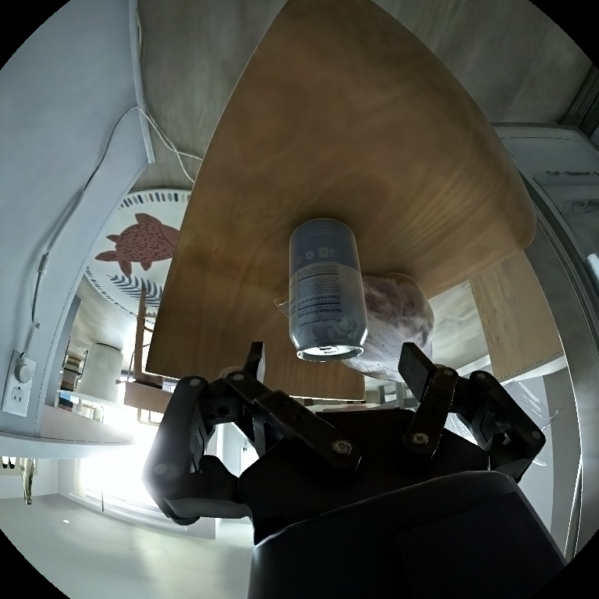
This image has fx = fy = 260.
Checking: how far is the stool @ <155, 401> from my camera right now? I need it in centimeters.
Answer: 117.0 cm
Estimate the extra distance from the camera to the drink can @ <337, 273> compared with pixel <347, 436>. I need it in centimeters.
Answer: 12.3 cm
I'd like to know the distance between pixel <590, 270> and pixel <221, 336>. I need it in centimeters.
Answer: 58.1 cm
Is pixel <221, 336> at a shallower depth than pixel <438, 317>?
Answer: yes
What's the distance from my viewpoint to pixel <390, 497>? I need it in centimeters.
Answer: 3.3 cm
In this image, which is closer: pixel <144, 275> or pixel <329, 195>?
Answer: pixel <329, 195>
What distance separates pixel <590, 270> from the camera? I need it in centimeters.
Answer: 22.2 cm
